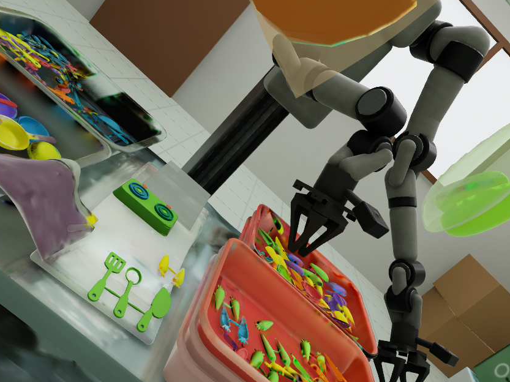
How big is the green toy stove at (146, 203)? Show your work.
True span ≈ 8.6 cm
Opposite edges: (122, 184), (173, 226)
Span in the image = √((173 − 122)² + (226 − 184)²) = 66 px
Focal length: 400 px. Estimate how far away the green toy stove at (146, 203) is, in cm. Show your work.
Distance = focal length × true span / span in the image = 400 × 8.6 / 66 = 52.1 cm
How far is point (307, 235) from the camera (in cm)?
59.1
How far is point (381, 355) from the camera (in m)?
0.811
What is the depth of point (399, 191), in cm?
91.3
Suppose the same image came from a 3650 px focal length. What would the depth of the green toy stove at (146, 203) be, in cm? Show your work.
Distance = focal length × true span / span in the image = 3650 × 8.6 / 66 = 475.6 cm
